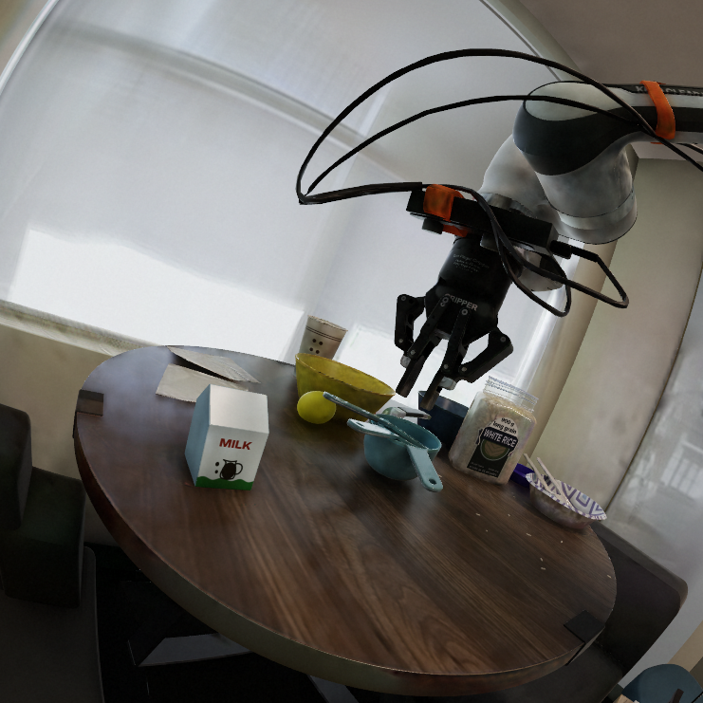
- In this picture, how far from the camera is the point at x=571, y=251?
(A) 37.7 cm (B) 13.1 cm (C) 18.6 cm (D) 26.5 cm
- D
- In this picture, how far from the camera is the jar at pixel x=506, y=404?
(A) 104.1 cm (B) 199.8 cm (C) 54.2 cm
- C
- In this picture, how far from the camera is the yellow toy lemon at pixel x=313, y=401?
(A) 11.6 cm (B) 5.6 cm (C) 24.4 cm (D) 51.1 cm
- D
